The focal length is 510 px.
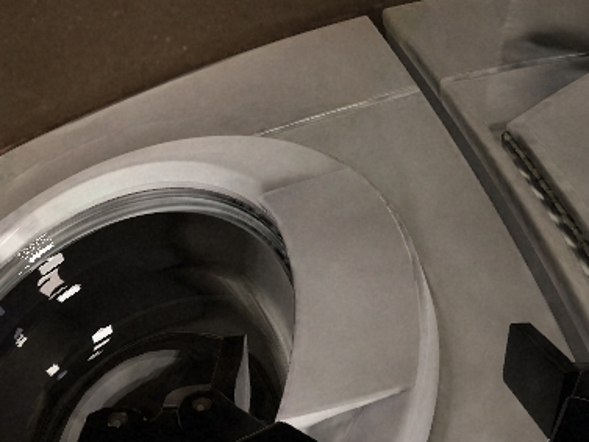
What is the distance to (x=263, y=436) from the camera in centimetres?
8.8

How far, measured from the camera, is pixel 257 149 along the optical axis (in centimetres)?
41.0

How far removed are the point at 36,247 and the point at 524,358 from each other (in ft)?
1.590

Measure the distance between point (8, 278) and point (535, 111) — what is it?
52.6cm

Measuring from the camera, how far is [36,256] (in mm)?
488

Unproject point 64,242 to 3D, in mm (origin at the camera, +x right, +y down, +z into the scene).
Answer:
(-237, 19, 493)

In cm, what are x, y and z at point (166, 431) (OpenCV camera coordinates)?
(-2.9, 4.7, 10.5)

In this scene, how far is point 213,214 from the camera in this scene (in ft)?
1.443

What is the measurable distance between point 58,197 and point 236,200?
0.205 meters

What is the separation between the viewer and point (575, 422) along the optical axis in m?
0.085

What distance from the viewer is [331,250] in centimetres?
29.2

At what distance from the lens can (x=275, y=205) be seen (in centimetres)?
34.2

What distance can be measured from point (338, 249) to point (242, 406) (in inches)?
6.73

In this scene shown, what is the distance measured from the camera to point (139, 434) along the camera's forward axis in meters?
0.098

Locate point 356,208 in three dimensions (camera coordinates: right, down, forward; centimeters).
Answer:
(3.8, -0.8, 31.4)

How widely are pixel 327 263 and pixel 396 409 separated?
9.7cm

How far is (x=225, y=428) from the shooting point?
9.7 centimetres

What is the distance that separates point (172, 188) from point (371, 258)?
0.241 metres
